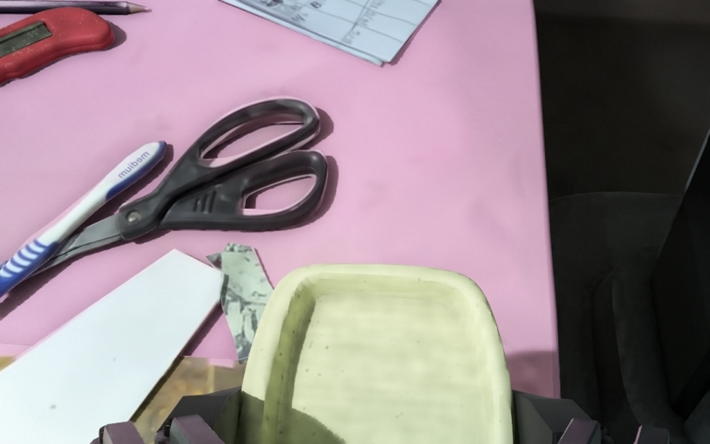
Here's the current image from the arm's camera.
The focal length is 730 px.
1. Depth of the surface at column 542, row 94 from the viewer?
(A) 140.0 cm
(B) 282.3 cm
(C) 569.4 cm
A
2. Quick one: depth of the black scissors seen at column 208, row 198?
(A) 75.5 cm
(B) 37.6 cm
B
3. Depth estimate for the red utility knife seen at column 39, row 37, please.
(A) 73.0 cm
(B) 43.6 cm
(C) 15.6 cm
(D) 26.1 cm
B
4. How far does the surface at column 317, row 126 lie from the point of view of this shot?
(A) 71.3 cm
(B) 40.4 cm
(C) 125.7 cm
B
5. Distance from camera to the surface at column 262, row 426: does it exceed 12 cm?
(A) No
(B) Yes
B
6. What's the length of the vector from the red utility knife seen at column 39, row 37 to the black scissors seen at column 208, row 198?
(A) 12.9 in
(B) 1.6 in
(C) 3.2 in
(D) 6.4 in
D
